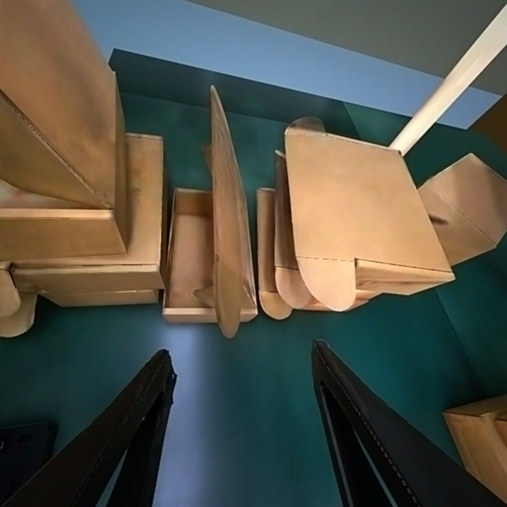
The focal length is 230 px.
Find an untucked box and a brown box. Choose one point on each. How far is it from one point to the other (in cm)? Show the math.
Untucked box: at (357, 231), depth ≈ 22.1 cm
Brown box: at (203, 239), depth ≈ 36.9 cm
Offset across the image ≈ 18.3 cm
Depth offset = 36.9 − 22.1 = 14.8 cm
Distance = √(offset across the image² + depth offset²) = √(18.3² + 14.8²) = 23.5 cm
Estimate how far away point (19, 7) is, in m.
0.118
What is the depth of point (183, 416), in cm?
25.8
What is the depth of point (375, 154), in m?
0.292
